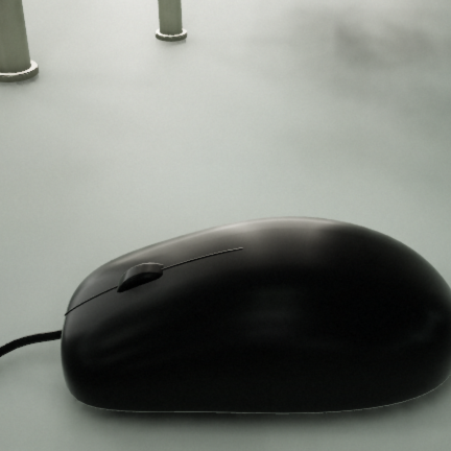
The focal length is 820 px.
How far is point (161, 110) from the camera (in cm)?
38.0
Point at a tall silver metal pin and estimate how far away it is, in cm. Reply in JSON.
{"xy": [5, 17], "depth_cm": 38.5}
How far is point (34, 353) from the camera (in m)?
0.232
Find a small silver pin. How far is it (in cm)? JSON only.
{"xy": [166, 6], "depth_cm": 45.1}
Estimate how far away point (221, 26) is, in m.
0.488
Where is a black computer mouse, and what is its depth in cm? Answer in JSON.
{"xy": [160, 307], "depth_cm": 20.9}
